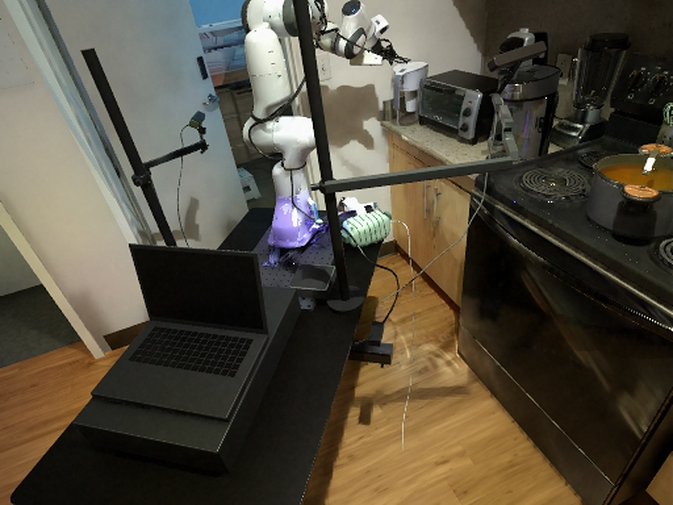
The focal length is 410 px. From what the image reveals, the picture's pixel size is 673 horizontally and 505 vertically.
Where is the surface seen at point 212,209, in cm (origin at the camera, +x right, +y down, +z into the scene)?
(-80.3, -27.6, 265.0)

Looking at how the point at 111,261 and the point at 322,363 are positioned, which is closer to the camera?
the point at 322,363

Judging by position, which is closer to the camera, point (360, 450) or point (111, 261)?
point (360, 450)

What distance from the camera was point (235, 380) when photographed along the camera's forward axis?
895 millimetres

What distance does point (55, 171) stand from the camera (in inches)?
66.81

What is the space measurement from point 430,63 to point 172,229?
1637mm

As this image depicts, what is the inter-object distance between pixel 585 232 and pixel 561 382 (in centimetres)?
50.3

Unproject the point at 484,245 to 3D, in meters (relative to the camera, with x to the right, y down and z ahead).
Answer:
(0.519, -0.025, 1.440)

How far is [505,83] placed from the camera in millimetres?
1159

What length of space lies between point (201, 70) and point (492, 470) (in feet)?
8.208

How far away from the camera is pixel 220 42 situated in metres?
3.084

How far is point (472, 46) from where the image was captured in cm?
210.2

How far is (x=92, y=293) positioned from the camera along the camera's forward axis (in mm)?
2026

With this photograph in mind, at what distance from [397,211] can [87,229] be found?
1570 millimetres

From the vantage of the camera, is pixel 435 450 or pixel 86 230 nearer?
pixel 435 450

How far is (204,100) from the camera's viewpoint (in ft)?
8.179

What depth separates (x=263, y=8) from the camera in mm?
1114
